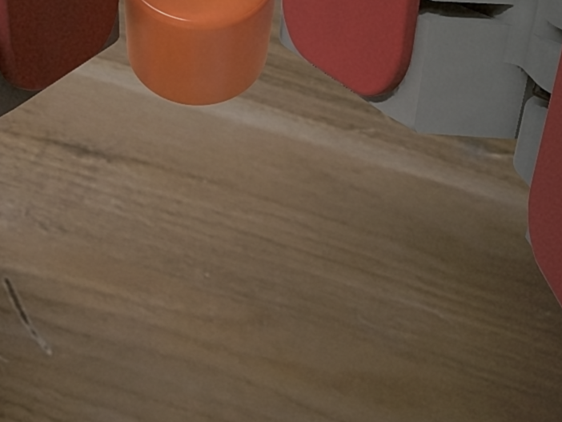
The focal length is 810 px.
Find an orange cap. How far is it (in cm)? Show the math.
Position in the image: (215, 37)
Edge pixels: (124, 6), (274, 6)
Span in the image = 274 − 124 = 150 px
Physical span ≈ 2.5 cm
Distance from the camera = focal length × physical span ÷ span in the image = 810 × 2.5 ÷ 150 = 13.5 cm
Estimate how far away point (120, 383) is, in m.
0.320
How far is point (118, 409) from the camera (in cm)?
31.5
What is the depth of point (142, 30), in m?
0.138
